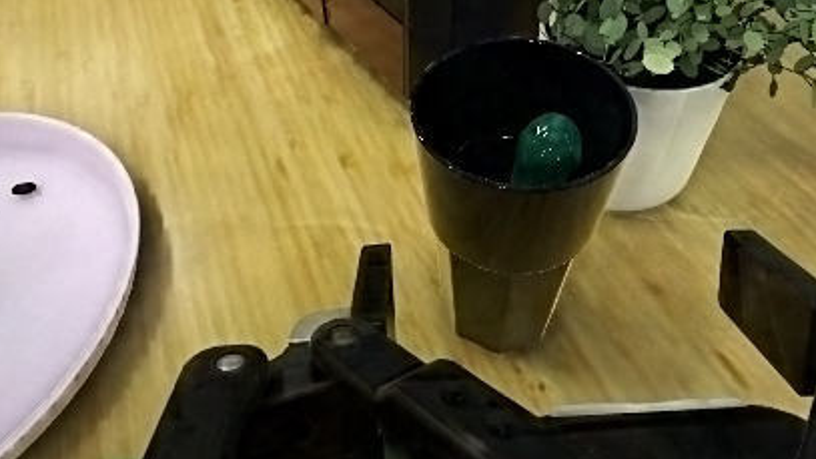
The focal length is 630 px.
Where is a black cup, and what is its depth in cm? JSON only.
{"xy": [502, 291], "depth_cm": 24.2}
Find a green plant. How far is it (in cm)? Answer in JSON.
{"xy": [662, 63], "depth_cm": 22.3}
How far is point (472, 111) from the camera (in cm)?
25.8
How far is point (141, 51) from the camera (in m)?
0.454
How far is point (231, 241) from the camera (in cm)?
33.5
